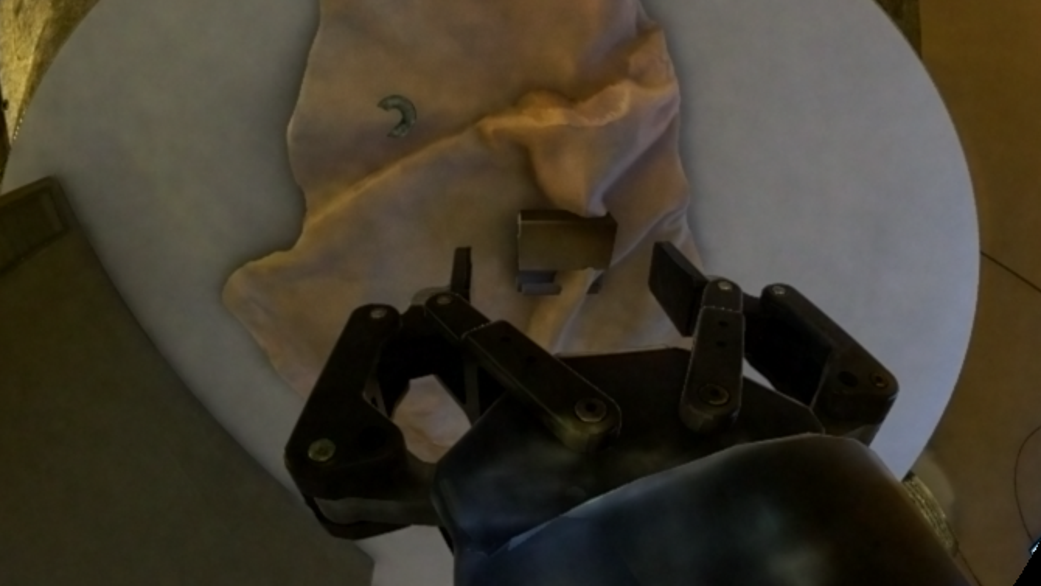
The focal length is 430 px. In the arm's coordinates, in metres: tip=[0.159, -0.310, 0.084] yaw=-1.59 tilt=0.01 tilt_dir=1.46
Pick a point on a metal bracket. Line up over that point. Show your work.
Metal bracket: pixel (553, 240)
Where the gripper would land: (556, 242)
Offset right in the image ≈ -0.001 m
Offset up in the image ≈ 0.001 m
Image right, in the arm's axes = (cos(yaw), sin(yaw)) = (cos(-1.59), sin(-1.59)) = (-0.019, -1.000)
Image up, in the arm's axes = (-sin(yaw), cos(yaw)) = (1.000, -0.019)
Move = offset right × image right + offset up × image up = -0.001 × (-0.019, -1.000) + 0.001 × (1.000, -0.019) = (0.001, 0.001) m
New position = tip + move = (0.159, -0.310) + (0.001, 0.001) = (0.160, -0.309) m
Distance to move = √(0.001² + 0.001²) = 0.001 m
Lined up to begin with (within 0.02 m)? 0.001 < 0.02, so yes
